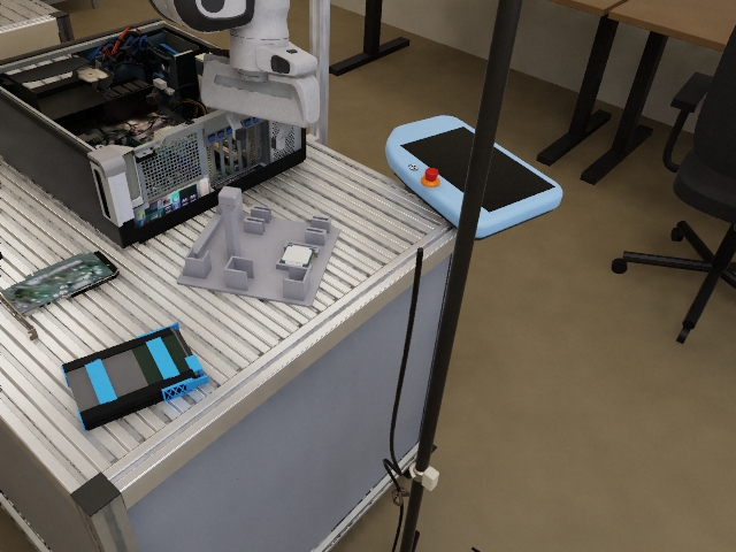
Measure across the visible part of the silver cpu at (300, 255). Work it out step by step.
Actual size: about 4.7 cm
Edges: (284, 253), (312, 258)
Apparent size = sqrt((312 - 284)^2 + (258 - 253)^2) = 28 px
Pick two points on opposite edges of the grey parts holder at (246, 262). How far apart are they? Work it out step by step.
Actual size: about 22.7 cm
Edges: (200, 233), (324, 273)
Apparent size = sqrt((324 - 200)^2 + (273 - 233)^2) = 130 px
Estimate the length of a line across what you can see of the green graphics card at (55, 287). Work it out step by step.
Actual size: about 16.9 cm
Edges: (16, 316), (101, 253)
Apparent size = sqrt((101 - 16)^2 + (316 - 253)^2) = 106 px
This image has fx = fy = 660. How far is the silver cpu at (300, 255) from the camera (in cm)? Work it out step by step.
Depth = focal length * actual size / apparent size = 660 * 4.7 / 28 = 110.8 cm
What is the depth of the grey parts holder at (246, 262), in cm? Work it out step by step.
Depth = focal length * actual size / apparent size = 660 * 22.7 / 130 = 115.2 cm
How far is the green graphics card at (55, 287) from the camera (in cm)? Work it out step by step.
Depth = focal length * actual size / apparent size = 660 * 16.9 / 106 = 105.2 cm
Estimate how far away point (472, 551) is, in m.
1.604
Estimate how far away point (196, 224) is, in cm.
117.8
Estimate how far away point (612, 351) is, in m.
2.142
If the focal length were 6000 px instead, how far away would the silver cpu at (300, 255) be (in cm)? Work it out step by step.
Depth = focal length * actual size / apparent size = 6000 * 4.7 / 28 = 1007.1 cm
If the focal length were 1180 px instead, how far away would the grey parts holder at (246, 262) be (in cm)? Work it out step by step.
Depth = focal length * actual size / apparent size = 1180 * 22.7 / 130 = 206.0 cm
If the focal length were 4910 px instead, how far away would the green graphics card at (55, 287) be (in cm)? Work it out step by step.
Depth = focal length * actual size / apparent size = 4910 * 16.9 / 106 = 782.8 cm
